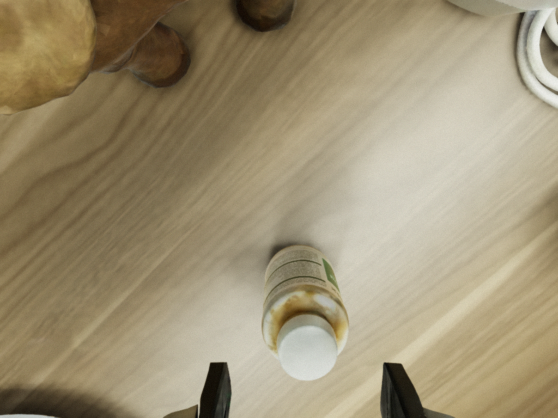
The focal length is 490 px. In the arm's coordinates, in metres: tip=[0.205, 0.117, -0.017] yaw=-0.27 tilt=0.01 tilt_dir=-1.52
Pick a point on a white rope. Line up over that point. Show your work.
White rope: pixel (527, 36)
Where the gripper would land: (302, 347)
Offset right in the image: about 0.124 m
Offset up in the image: about 0.136 m
Image right, in the arm's axes = (cos(yaw), sin(yaw)) = (cos(-0.27), sin(-0.27)) = (0.964, -0.267)
Image up, in the arm's axes = (-sin(yaw), cos(yaw)) = (0.267, 0.964)
Move = offset right * image right + offset up * image up = 0.124 * (0.964, -0.267) + 0.136 * (0.267, 0.964) = (0.156, 0.098) m
Goal = tip + move = (0.205, 0.117) + (0.156, 0.098) = (0.361, 0.215) m
Distance to move = sqrt(0.156^2 + 0.098^2) = 0.184 m
Lined up to begin with (within 0.02 m)? 0.184 >= 0.02, so no
